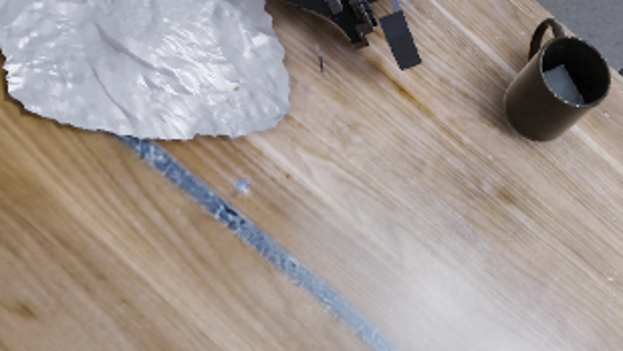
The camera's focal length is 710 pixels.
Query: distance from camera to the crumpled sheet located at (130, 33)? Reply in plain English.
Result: Approximately 30.6 inches.
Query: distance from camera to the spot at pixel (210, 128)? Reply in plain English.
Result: Approximately 30.4 inches.
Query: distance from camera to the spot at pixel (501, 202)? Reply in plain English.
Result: Approximately 31.0 inches.
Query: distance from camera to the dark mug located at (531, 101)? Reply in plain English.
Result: Approximately 29.7 inches.
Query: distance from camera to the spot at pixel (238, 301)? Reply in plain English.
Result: Approximately 28.5 inches.
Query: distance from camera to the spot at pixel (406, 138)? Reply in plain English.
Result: Approximately 31.5 inches.
